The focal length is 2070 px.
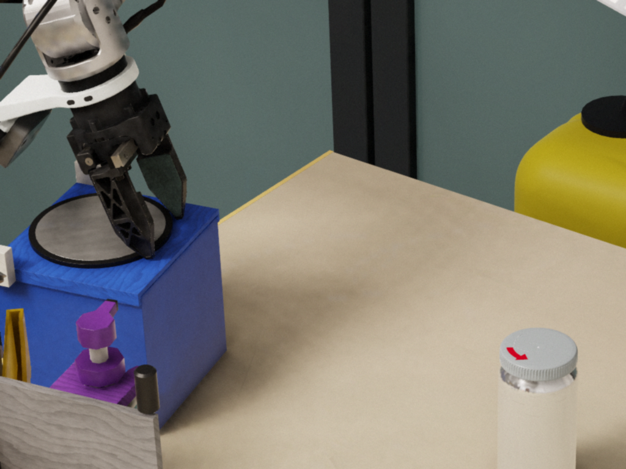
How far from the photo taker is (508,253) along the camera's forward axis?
1686 millimetres

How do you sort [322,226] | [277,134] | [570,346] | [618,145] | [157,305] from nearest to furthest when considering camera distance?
[570,346], [157,305], [322,226], [618,145], [277,134]

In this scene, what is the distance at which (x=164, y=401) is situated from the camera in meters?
1.489

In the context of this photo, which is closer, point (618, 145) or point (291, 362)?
point (291, 362)

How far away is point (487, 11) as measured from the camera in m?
2.255

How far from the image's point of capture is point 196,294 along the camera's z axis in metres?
1.507

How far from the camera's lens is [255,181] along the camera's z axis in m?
2.593

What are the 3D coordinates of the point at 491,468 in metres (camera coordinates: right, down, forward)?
(0.124, 0.162, 1.436)

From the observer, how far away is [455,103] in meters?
2.339

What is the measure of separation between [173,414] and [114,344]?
8.4cm

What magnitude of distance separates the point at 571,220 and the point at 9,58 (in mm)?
789

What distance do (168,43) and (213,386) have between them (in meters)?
1.108

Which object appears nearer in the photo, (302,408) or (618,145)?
(302,408)

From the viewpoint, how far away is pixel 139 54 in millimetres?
2622

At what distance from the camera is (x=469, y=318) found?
1603 mm

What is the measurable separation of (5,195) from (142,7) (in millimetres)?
461

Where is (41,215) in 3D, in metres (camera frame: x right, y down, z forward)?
(-0.198, -0.014, 1.511)

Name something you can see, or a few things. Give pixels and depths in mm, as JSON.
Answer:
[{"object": "round grey lid", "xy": [523, 356], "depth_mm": 1353}, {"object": "pump bottle", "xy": [95, 334], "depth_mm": 1197}]
